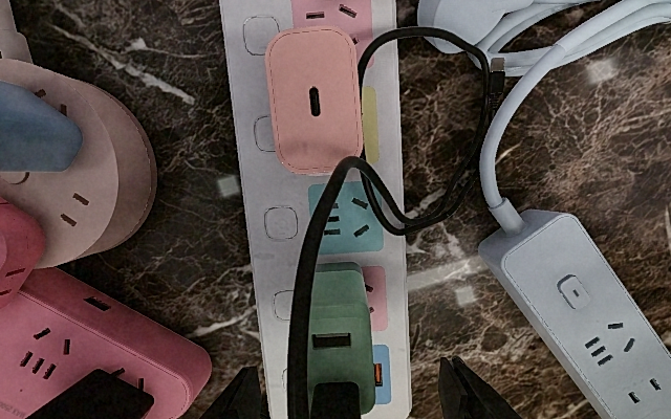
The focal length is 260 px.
Query: Camera distance of the spot at x=553, y=397?
Result: 17.3 centimetres
Query: Depth to the pink round socket seen at x=74, y=220, please.
Result: 13.0 centimetres
Query: Compare the depth of the orange pink plug seen at x=322, y=61 and the slim power strip seen at x=583, y=306; which is closer to the camera?
Result: the orange pink plug
